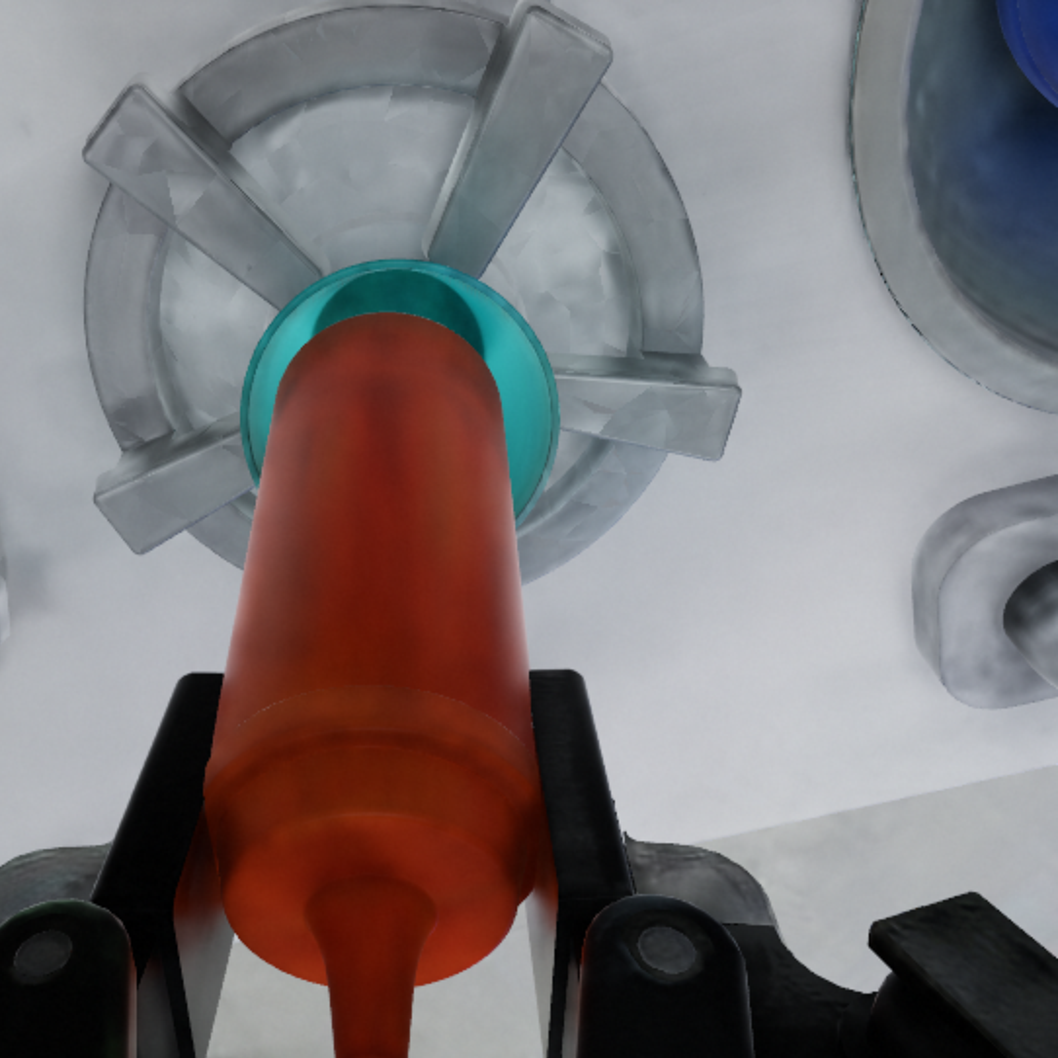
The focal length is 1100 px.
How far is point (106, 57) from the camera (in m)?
0.211
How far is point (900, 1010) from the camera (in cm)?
7.7
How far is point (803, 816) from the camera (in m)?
0.330
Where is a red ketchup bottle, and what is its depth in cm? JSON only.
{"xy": [383, 487], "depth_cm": 12.6}
